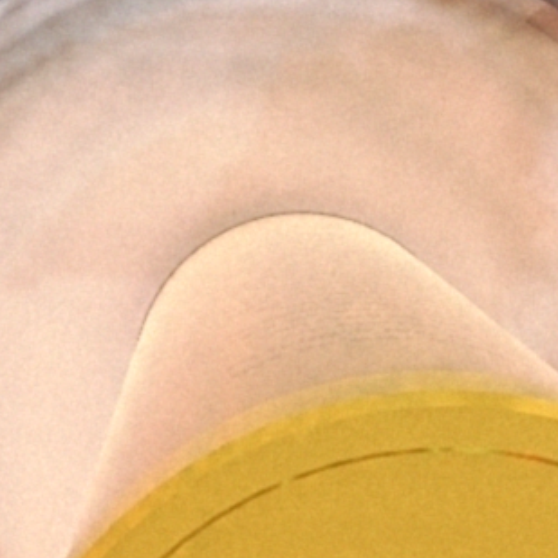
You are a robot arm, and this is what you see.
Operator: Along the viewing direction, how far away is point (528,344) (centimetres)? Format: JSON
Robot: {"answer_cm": 31.7}
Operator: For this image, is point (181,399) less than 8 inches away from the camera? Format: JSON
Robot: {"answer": true}
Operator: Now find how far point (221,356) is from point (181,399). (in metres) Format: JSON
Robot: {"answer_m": 0.011}
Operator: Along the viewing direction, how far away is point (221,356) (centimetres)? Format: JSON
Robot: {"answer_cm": 16.4}
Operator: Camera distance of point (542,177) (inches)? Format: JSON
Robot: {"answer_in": 12.3}
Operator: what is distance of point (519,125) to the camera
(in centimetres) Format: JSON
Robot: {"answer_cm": 31.1}
